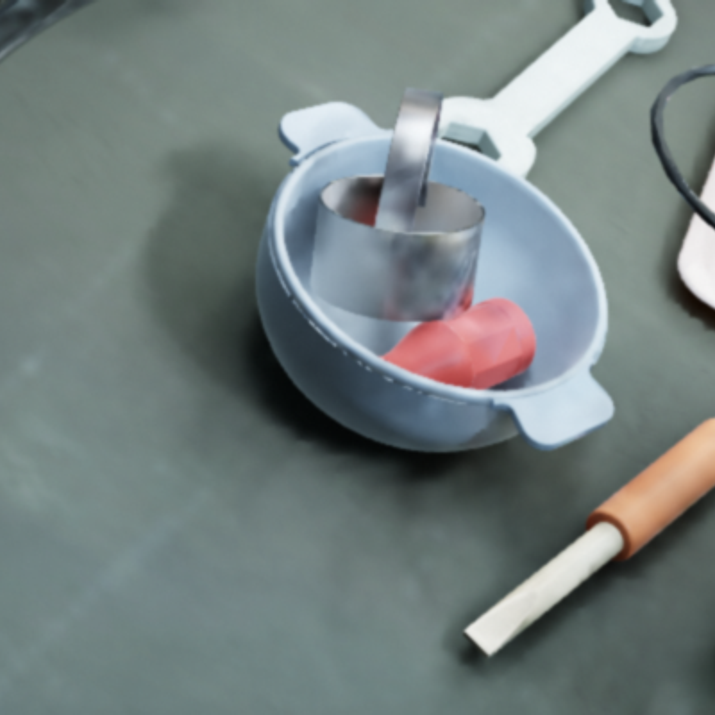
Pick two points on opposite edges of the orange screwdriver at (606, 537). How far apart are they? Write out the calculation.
Real size ≈ 1.9 cm
Edge pixels: (588, 515), (624, 559)
Size in pixels = √((624 − 588)² + (559 − 515)²) = 57 px
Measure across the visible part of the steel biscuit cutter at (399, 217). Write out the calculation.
Real size ≈ 7.8 cm
Edge pixels: (385, 319), (418, 89)
Size in pixels = √((418 − 385)² + (319 − 89)²) = 232 px
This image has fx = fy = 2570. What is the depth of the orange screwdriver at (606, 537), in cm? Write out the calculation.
Distance = focal length × real size / size in pixels = 2570 × 1.9 / 57 = 85.7 cm
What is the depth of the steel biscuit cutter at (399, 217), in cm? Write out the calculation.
Distance = focal length × real size / size in pixels = 2570 × 7.8 / 232 = 86.4 cm
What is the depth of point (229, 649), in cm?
80.8
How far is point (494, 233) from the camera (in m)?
0.922
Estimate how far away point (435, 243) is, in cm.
86.2
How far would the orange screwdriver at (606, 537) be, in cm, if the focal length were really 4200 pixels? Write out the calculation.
Distance = focal length × real size / size in pixels = 4200 × 1.9 / 57 = 140.0 cm
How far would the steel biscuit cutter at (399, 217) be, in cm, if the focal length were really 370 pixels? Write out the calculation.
Distance = focal length × real size / size in pixels = 370 × 7.8 / 232 = 12.4 cm
